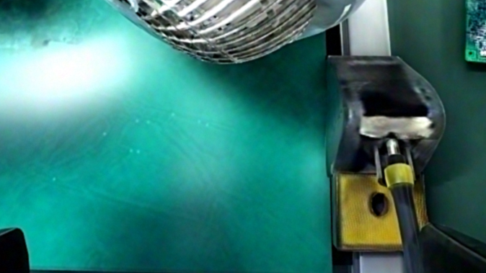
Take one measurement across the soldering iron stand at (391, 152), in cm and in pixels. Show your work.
Physical span ≈ 9.0 cm
Edge pixels: (325, 152), (433, 152)
Apparent span = 433 − 325 = 108 px
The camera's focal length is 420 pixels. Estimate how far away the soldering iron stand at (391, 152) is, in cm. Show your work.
Depth = focal length × physical span ÷ apparent span = 420 × 9.0 ÷ 108 = 35.0 cm
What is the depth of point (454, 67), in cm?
42.2
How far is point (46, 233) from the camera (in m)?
0.39
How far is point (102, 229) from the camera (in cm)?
38.9
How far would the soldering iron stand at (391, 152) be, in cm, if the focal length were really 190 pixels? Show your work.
Depth = focal length × physical span ÷ apparent span = 190 × 9.0 ÷ 108 = 15.8 cm
